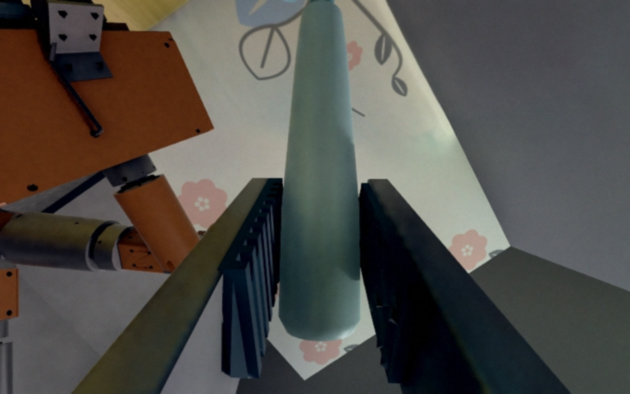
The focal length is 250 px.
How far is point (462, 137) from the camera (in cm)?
49.7
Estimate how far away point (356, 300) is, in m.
0.063
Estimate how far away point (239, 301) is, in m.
0.038
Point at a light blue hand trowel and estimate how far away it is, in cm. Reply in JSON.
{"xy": [324, 315], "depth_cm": 5.8}
